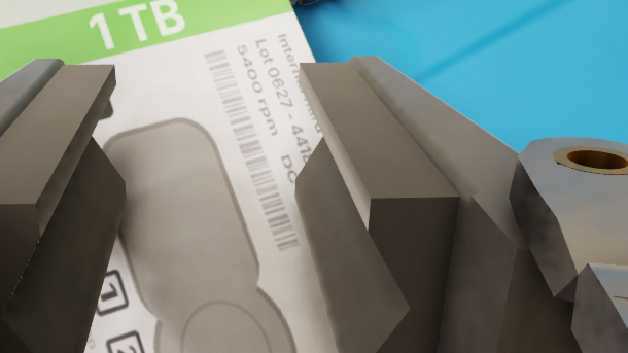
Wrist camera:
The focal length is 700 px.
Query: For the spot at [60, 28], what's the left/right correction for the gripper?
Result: Left by 2.7 centimeters
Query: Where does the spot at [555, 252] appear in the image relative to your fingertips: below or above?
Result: Below
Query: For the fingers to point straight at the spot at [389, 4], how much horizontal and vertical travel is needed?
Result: Right by 3.7 centimeters, up by 1.3 centimeters
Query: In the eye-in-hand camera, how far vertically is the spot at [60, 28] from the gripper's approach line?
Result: Up by 1.1 centimeters
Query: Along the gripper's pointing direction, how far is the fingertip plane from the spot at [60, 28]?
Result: 2.9 centimeters
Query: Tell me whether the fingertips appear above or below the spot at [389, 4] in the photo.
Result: Below
